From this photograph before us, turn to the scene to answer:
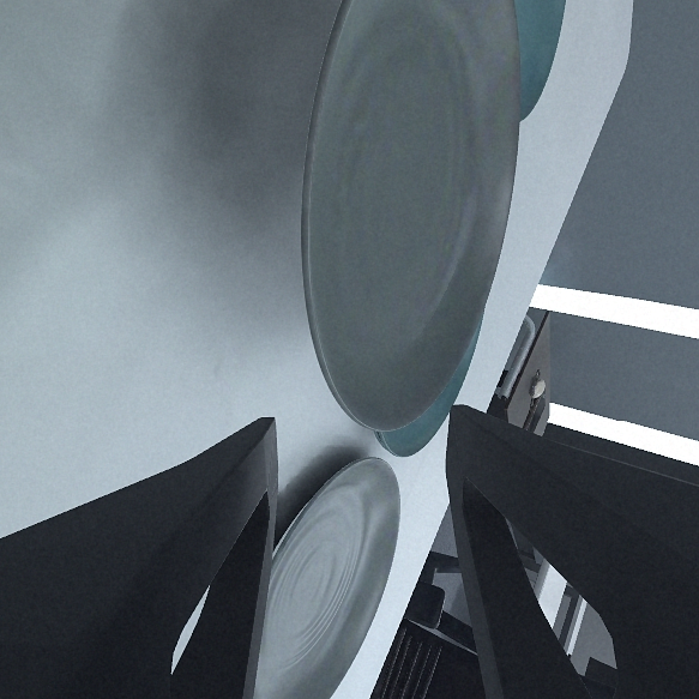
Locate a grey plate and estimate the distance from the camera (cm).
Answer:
(427, 31), 21.4 cm

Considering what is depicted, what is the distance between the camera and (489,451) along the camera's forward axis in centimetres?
8.0

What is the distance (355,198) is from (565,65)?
1.727ft

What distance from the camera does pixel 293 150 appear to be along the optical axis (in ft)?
0.88

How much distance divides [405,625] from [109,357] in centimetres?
105.5

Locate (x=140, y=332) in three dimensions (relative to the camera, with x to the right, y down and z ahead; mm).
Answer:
(-77, -6, 217)

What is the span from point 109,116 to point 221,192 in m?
0.06

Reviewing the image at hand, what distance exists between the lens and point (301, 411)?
1.073 feet

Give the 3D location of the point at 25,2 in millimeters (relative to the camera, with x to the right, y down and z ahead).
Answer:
(-87, -93, 157)

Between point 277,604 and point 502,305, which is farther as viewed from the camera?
point 502,305

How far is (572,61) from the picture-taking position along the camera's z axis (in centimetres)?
62.9

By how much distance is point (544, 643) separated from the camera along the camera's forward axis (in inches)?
3.20

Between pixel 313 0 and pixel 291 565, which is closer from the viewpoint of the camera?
pixel 313 0

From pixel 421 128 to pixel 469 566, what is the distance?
182 millimetres

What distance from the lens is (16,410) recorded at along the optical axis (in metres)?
0.18

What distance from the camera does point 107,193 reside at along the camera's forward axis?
0.19 m

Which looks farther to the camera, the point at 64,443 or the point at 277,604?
the point at 277,604

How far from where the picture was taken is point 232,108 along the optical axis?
0.753ft
